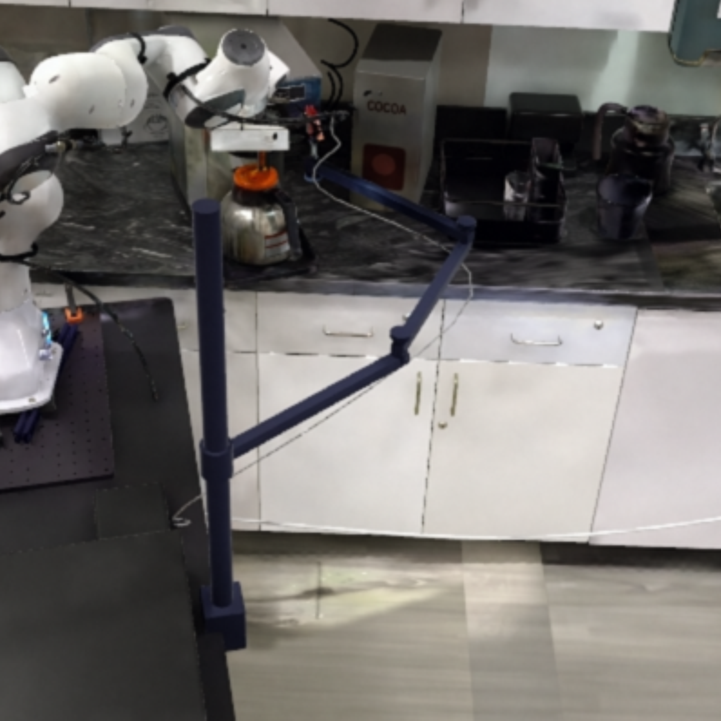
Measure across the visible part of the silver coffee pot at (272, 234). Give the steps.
Real size ≈ 16.1 cm
Edges: (254, 190), (264, 266)
Apparent size = √((264 − 254)² + (266 − 190)²) = 77 px
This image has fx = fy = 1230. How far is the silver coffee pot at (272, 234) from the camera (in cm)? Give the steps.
Distance = focal length × real size / apparent size = 1230 × 16.1 / 77 = 257.2 cm
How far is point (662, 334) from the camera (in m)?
2.64
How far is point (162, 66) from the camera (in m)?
2.00
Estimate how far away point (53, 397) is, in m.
2.13
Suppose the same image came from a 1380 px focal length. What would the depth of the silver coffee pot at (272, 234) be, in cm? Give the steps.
Distance = focal length × real size / apparent size = 1380 × 16.1 / 77 = 288.5 cm
